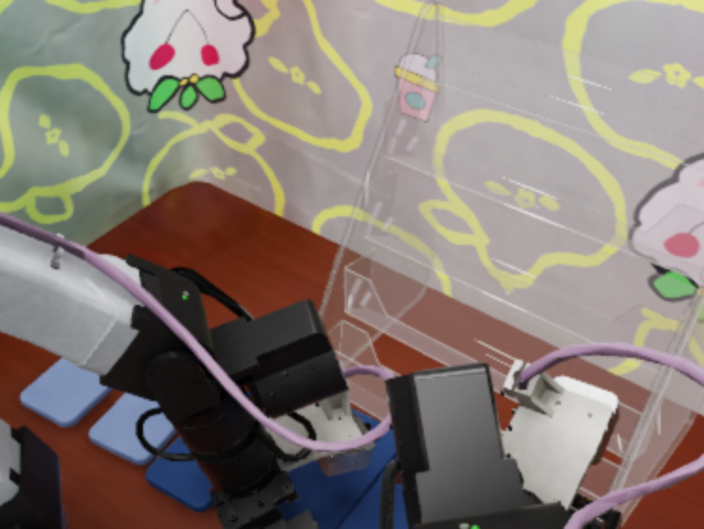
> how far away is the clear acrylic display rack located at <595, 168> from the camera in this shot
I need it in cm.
Maybe 72.3 cm.
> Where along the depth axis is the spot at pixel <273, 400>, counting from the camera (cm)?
That's 61.1 cm.
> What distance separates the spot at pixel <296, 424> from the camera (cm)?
About 69.6 cm from the camera.
